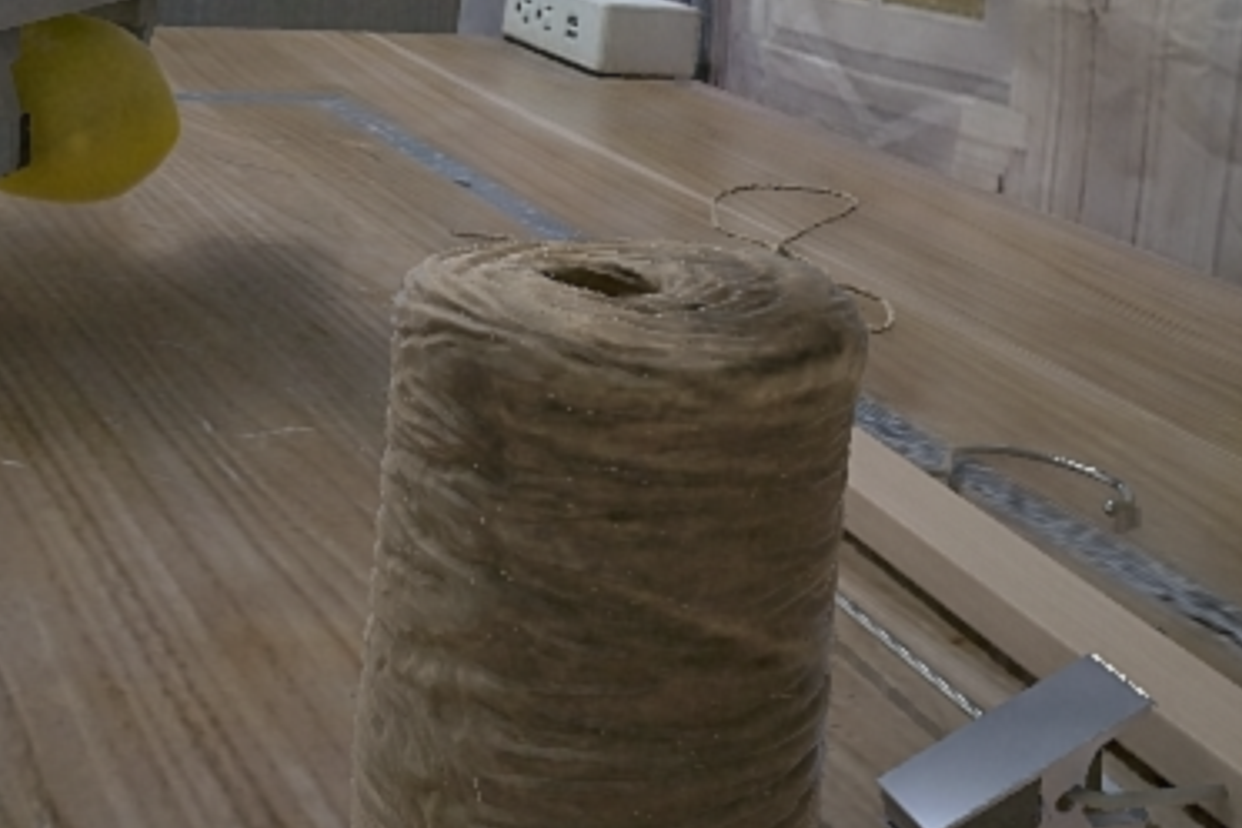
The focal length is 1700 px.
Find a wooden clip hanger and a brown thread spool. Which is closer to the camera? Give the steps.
Wooden clip hanger: at (1160, 689), depth ≈ 33.8 cm
Brown thread spool: at (659, 522), depth ≈ 21.9 cm
Depths: 21.9 < 33.8
Answer: brown thread spool
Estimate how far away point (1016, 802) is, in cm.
29.6
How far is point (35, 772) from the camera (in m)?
0.296
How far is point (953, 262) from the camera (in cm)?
71.2
